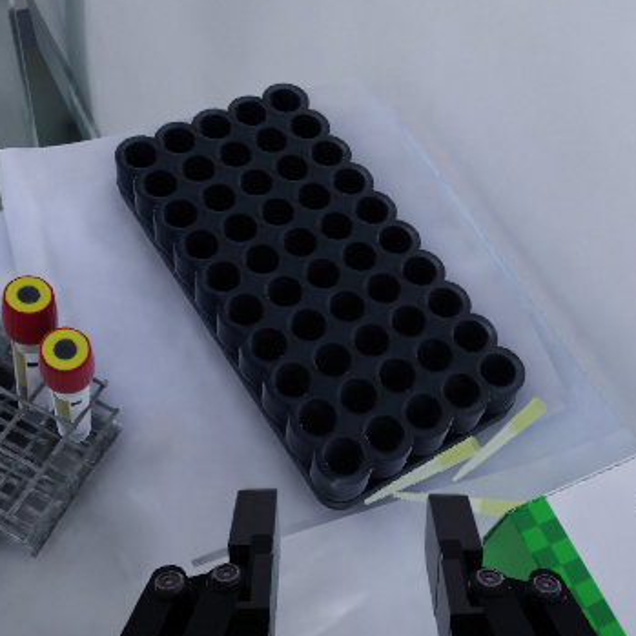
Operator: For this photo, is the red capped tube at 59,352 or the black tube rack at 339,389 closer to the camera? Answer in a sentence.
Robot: Checking the red capped tube at 59,352 against the black tube rack at 339,389, the one with less depth is the red capped tube.
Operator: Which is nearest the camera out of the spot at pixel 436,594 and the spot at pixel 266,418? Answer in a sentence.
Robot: Of the spot at pixel 266,418 and the spot at pixel 436,594, the one nearer the lens is the spot at pixel 436,594.
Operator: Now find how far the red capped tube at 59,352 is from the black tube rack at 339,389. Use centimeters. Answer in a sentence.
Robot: The distance separating the black tube rack at 339,389 and the red capped tube at 59,352 is roughly 11.0 cm.
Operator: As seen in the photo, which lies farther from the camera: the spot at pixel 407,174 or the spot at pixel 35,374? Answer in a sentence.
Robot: Of the spot at pixel 407,174 and the spot at pixel 35,374, the camera is farther from the spot at pixel 407,174.
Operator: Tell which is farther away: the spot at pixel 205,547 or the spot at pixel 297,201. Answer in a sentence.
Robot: In this photo, of the spot at pixel 205,547 and the spot at pixel 297,201, the more distant one is the spot at pixel 297,201.
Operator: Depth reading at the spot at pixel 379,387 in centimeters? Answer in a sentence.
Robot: Relative to the camera, the spot at pixel 379,387 sits at a depth of 32.9 cm.
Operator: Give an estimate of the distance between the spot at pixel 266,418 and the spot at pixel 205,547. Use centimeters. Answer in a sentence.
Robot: The spot at pixel 266,418 and the spot at pixel 205,547 sit about 5.6 cm from each other.
